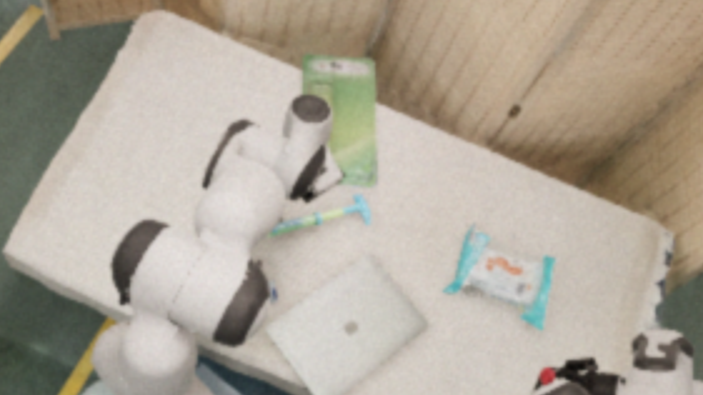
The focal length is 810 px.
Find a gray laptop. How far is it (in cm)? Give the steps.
Pixel: (321, 333)
Edge pixels: (292, 369), (397, 287)
Span in the image = √((397 − 292)² + (369 − 287)²) = 133 px
True span ≈ 30.0 cm
Depth = focal length × true span ÷ span in the image = 810 × 30.0 ÷ 133 = 182.7 cm
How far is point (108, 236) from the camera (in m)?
1.782
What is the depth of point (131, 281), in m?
1.045
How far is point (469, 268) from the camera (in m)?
1.844
